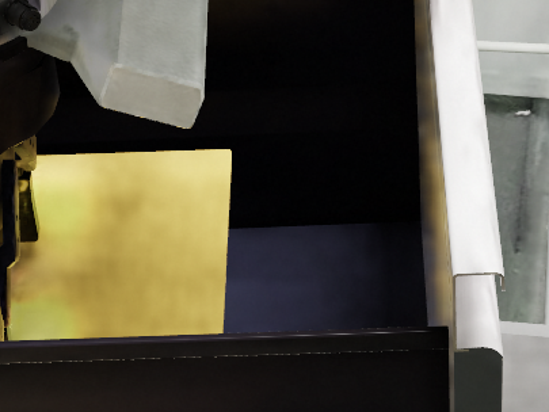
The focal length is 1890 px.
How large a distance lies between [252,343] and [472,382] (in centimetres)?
8.1

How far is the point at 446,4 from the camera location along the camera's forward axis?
2.299ft

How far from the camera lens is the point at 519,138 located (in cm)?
255.1

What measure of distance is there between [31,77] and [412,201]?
1.116 ft

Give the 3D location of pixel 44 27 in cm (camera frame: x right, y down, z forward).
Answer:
(-8.8, -6.8, 71.8)

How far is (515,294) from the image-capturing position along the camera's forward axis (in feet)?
7.645

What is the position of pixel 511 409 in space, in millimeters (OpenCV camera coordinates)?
(145, 125, 1171)

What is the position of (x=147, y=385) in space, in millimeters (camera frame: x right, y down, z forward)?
(-46, 65, 680)

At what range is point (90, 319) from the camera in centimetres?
84.5

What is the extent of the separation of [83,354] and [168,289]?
19.3cm

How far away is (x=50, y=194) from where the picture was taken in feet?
2.989

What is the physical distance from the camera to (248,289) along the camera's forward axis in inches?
39.46

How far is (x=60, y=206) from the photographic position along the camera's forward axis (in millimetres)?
904

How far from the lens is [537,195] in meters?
2.463

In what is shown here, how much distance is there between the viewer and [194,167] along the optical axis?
3.019ft
